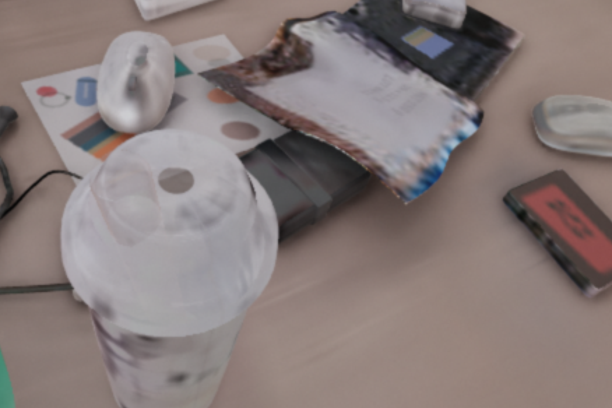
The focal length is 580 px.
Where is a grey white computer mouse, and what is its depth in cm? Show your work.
Position in the image: (584, 113)
Edges: (583, 153), (590, 96)
Apparent size = √((590 - 583)² + (153 - 96)²) = 57 px
Real size ≈ 6.2 cm
Depth = focal length · real size / apparent size = 580 · 6.2 / 57 = 63.1 cm
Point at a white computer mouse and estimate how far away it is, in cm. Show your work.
Position in the image: (134, 111)
Edges: (97, 82), (174, 82)
Apparent size = 174 - 97 = 77 px
Real size ≈ 6.6 cm
Depth = focal length · real size / apparent size = 580 · 6.6 / 77 = 49.7 cm
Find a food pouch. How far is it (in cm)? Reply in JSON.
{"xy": [357, 115], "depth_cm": 52.6}
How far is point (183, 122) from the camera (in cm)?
53.2
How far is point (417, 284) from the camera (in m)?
0.47
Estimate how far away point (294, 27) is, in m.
0.63
